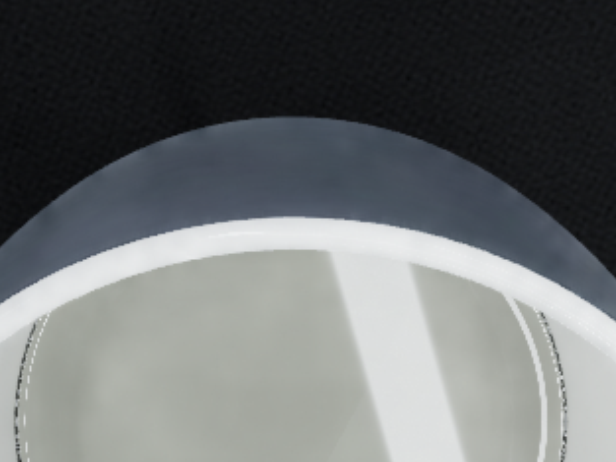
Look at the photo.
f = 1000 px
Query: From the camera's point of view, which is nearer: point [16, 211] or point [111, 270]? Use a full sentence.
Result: Comparing how far point [16, 211] and point [111, 270] are from the camera, the nearer is point [111, 270].
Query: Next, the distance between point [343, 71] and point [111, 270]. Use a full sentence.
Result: Measured point to point, point [343, 71] and point [111, 270] are 136 millimetres apart.
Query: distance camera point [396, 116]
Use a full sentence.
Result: Point [396, 116] has a depth from the camera of 201 millimetres.
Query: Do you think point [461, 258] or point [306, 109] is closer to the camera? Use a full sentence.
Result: Point [461, 258] and point [306, 109] differ in depth, and the closer of them is point [461, 258].
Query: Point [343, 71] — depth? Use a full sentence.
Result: Point [343, 71] has a depth from the camera of 200 millimetres.
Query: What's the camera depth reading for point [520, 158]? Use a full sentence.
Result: Judging by eye, point [520, 158] is 202 millimetres from the camera.
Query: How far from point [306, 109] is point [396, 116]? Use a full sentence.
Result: Measured in 3D, the distance from point [396, 116] to point [306, 109] is 18 millimetres.
